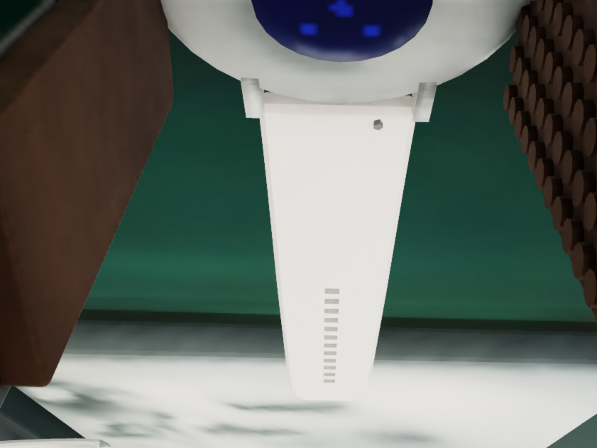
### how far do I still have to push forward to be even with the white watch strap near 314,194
0.016 metres ahead.

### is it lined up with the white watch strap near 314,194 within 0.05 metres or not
yes

